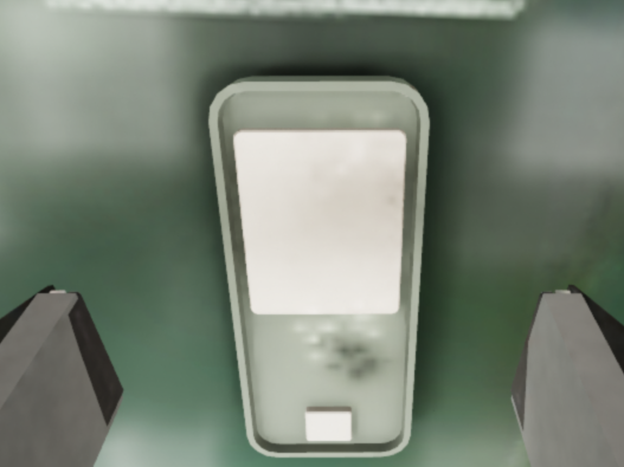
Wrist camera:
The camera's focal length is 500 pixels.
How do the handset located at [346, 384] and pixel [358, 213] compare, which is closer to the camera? pixel [358, 213]
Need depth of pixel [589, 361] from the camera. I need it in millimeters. approx. 64 mm
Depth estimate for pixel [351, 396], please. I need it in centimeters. approx. 15 cm
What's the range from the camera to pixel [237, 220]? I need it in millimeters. approx. 128 mm
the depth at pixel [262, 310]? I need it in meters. approx. 0.14 m
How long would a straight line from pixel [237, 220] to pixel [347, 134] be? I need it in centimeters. approx. 4 cm
